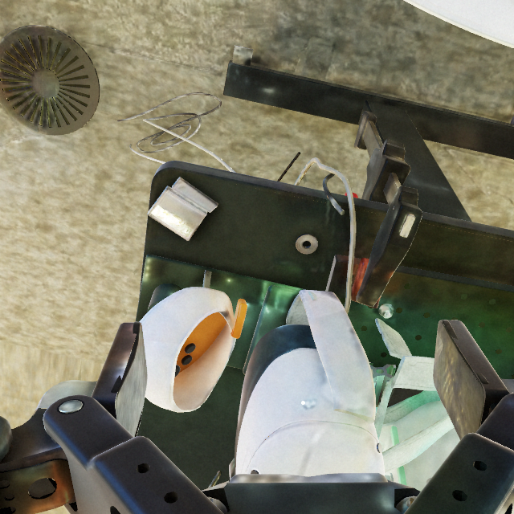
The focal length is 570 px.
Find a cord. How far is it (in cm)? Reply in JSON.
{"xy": [298, 181], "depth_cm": 58.9}
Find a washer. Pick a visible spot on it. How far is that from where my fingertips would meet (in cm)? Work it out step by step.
Where the fingertips would meet: at (288, 327), depth: about 18.2 cm
Washer: at (312, 245), depth: about 48.9 cm
Ahead = object depth - fingertip depth = 48.9 - 18.2 = 30.7 cm
Right of the fingertips: about 3.8 cm
Down from the fingertips: about -3.3 cm
Distance = sqrt(ahead^2 + right^2 + down^2) = sqrt(30.7^2 + 3.8^2 + (-3.3)^2) = 31.1 cm
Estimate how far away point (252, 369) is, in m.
0.400
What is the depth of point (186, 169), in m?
0.465
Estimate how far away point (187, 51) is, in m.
1.119
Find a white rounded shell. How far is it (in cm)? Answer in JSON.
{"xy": [176, 377], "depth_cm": 45.8}
